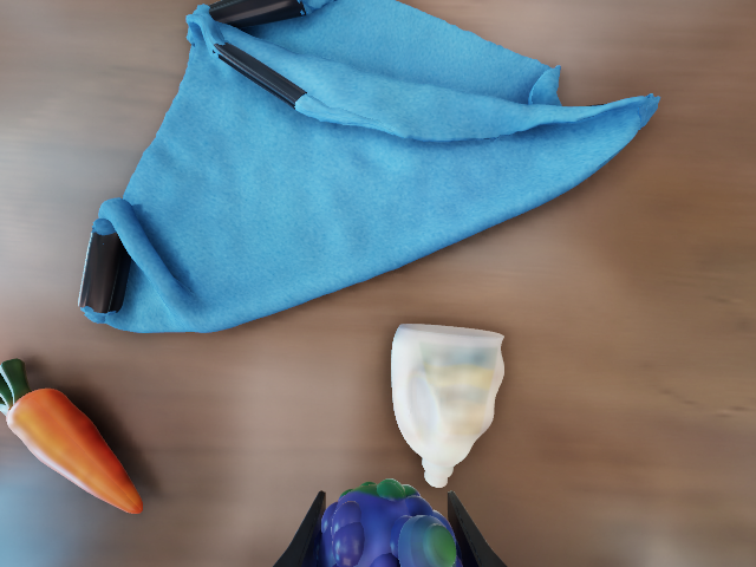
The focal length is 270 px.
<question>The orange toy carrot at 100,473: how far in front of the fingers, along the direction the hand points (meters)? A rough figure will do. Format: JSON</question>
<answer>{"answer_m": 0.05}</answer>
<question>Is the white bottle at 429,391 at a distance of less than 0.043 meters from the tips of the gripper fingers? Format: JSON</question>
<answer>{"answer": false}</answer>
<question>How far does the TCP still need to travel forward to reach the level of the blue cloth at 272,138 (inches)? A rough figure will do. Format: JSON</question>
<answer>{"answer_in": 1}</answer>
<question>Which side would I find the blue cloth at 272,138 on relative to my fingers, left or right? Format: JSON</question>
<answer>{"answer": "left"}</answer>
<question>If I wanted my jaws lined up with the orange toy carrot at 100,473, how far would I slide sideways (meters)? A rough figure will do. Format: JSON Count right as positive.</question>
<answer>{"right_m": -0.17}</answer>
